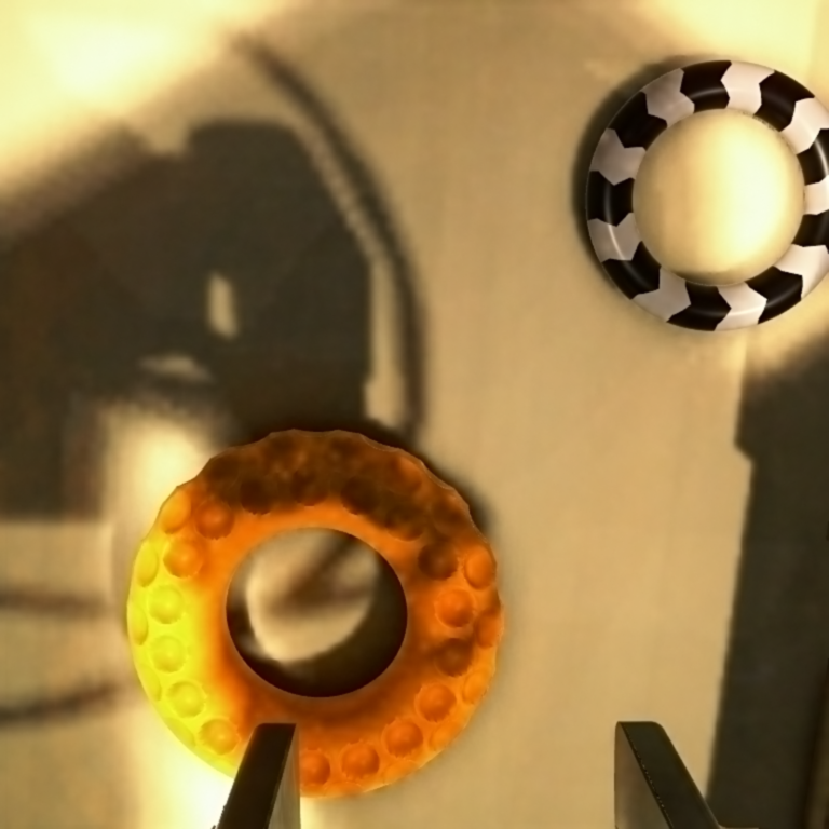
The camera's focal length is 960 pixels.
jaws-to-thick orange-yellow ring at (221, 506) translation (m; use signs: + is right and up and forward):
[-0.05, 0.03, 0.07]
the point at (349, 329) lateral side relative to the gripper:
left
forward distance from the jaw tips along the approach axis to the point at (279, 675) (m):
0.09
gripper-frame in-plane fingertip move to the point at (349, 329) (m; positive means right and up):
[-0.02, 0.07]
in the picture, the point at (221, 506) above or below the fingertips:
above
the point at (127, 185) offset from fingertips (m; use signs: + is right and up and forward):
[-0.08, 0.10, 0.09]
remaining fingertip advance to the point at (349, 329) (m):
0.09
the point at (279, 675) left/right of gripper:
left
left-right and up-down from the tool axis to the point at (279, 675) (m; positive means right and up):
[-0.04, -0.02]
